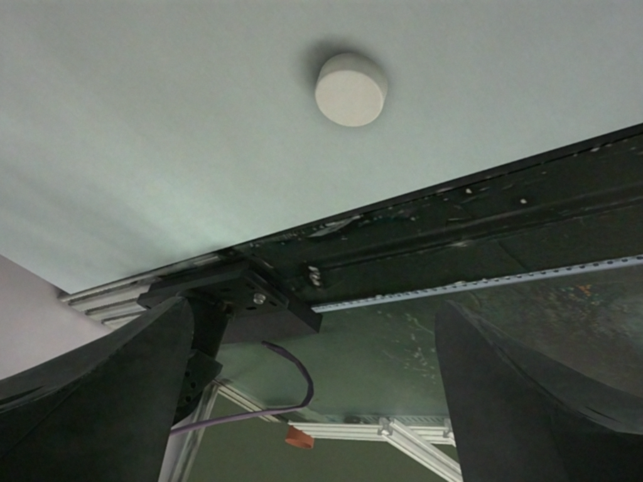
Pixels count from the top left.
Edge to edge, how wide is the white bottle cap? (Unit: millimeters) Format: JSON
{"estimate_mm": 41}
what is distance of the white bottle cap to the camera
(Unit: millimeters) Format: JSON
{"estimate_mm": 286}
